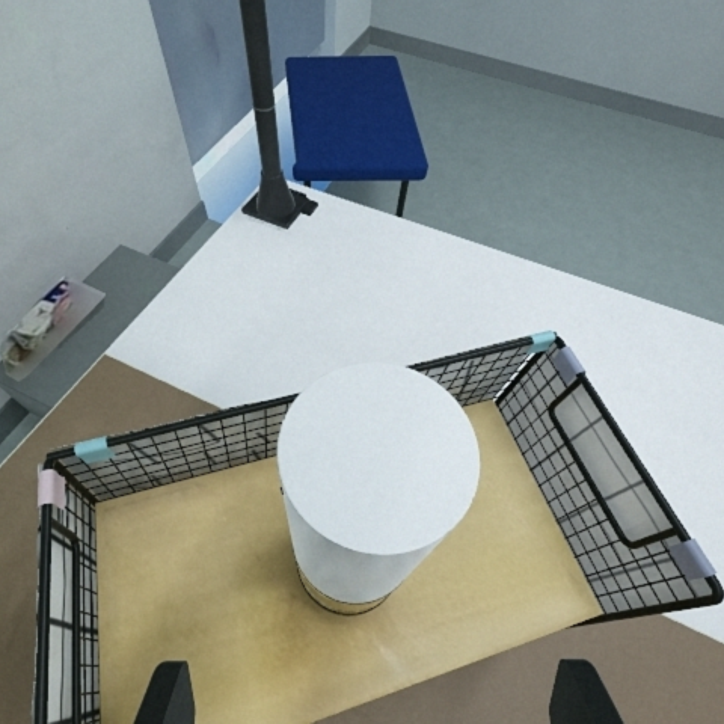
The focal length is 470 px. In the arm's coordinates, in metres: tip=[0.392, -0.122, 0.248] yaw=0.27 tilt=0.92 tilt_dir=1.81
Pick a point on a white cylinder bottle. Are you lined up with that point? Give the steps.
White cylinder bottle: at (403, 456)
Where the gripper would land if lowered vertically: (344, 647)
Gap right in the picture ≈ 0.009 m
Gap up in the picture ≈ 0.042 m
Picture right, in the arm's axes = (cos(yaw), sin(yaw)) = (cos(0.27), sin(0.27)) = (0.964, 0.267)
Picture up, in the arm's axes = (-sin(yaw), cos(yaw)) = (-0.267, 0.964)
Move = gap right × picture right + gap up × picture up = 0.009 × (0.964, 0.267) + 0.042 × (-0.267, 0.964) = (-0.003, 0.043) m
Goal = tip + move = (0.392, -0.122) + (-0.003, 0.043) = (0.389, -0.079) m
Distance to move = √((-0.003)² + 0.043²) = 0.043 m
Lined up (within 0.02 m)? 0.043 ≥ 0.02, so no
